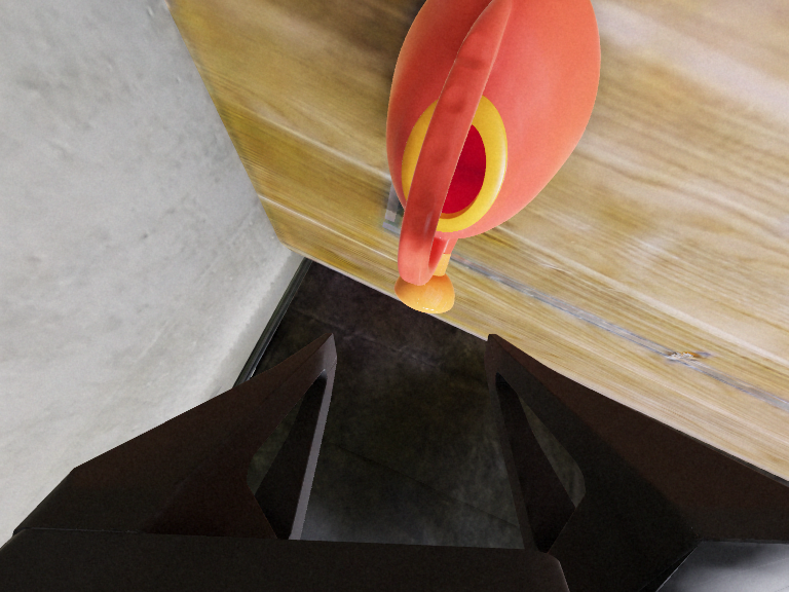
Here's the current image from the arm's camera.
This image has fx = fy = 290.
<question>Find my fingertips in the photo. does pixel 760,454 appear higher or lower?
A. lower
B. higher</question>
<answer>A</answer>
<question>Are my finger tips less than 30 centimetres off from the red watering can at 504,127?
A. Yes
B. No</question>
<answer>A</answer>
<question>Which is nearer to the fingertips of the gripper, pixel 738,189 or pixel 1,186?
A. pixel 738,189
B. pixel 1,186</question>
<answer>A</answer>
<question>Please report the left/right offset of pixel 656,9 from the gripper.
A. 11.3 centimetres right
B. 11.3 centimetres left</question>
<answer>A</answer>
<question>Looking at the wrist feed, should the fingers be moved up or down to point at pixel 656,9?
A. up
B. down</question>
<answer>A</answer>
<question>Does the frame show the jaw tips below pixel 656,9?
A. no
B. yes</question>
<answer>B</answer>
